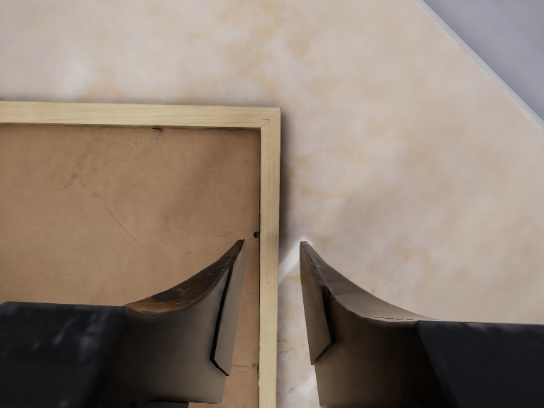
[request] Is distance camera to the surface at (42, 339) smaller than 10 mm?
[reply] No
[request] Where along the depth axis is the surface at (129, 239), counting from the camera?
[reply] Approximately 183 mm.
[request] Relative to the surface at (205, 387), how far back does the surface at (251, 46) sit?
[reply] Roughly 104 mm.
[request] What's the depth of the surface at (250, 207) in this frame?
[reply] It's about 183 mm away.
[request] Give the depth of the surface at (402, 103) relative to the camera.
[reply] Its depth is about 187 mm.
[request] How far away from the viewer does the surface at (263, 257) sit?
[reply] Estimated at 182 mm.
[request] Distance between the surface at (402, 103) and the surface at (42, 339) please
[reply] I'd say 237 mm.
